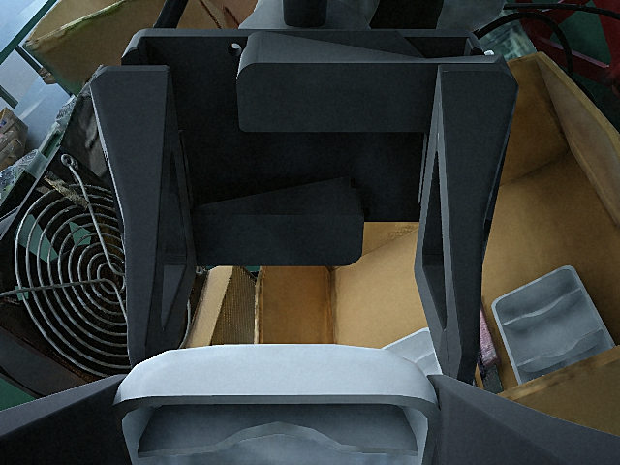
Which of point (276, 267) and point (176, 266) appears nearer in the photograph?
point (176, 266)

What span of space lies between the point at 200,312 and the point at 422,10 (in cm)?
23.8

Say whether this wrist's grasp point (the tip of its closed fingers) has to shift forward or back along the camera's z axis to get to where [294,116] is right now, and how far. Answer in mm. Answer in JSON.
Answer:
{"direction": "forward", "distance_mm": 82}

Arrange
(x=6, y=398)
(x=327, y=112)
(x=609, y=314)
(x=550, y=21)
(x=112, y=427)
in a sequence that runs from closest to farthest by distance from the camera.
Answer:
(x=112, y=427) < (x=327, y=112) < (x=609, y=314) < (x=550, y=21) < (x=6, y=398)

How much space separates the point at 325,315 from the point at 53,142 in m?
1.052

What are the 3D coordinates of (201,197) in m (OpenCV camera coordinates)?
(-0.036, -0.012, 0.225)

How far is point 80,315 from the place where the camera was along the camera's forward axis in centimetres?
35.3

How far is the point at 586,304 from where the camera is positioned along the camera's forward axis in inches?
12.26

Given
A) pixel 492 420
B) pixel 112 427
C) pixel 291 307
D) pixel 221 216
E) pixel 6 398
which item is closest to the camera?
pixel 492 420

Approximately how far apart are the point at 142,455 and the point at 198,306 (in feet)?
1.117

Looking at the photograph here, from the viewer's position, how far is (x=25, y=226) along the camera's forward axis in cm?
100.5

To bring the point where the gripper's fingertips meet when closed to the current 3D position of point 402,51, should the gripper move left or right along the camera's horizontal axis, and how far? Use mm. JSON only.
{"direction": "right", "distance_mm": 30}

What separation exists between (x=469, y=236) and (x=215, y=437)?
0.073 m

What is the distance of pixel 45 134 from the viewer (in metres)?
1.394

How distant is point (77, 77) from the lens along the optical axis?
750 millimetres

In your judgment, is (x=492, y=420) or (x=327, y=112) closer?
(x=492, y=420)

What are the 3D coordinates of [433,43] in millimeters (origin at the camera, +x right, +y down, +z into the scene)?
(35, -54, 193)

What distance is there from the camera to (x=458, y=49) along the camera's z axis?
0.639ft

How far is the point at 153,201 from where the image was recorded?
0.492 ft

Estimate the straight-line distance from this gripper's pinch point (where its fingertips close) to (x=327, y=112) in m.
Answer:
0.101

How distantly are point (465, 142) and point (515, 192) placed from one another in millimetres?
259

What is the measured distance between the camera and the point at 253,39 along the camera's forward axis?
188 mm

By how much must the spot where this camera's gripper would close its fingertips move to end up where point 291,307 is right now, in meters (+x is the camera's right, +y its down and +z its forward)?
(-0.007, 0.016, 0.288)

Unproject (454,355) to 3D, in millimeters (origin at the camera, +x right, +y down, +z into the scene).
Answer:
(29, 25, 139)

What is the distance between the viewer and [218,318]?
1.344 feet

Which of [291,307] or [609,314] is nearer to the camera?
[609,314]

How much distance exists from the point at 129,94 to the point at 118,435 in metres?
0.099
